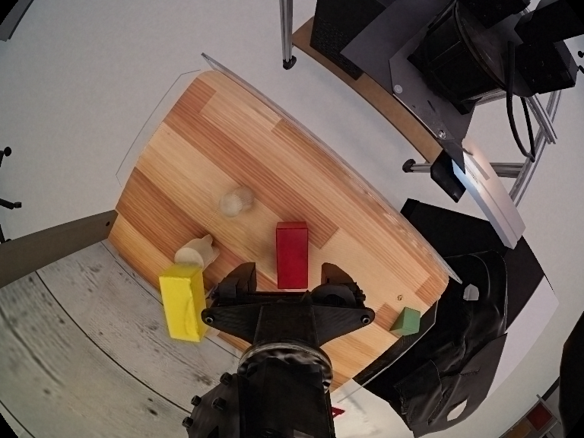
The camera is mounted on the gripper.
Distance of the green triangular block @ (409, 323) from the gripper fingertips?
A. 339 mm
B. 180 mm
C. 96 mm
B
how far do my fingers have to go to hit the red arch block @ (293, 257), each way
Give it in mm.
right by 4 mm, up by 4 mm, forward by 30 mm
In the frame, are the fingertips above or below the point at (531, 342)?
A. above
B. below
A
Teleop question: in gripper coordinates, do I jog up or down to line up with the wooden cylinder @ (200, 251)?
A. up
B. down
A
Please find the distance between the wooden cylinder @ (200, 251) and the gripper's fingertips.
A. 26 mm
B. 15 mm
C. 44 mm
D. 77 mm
D
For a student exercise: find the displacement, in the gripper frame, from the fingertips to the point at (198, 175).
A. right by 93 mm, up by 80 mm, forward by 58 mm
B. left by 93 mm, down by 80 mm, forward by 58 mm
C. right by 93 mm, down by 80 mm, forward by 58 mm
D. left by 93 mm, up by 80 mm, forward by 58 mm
D
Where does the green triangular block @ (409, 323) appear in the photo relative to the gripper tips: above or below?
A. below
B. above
A
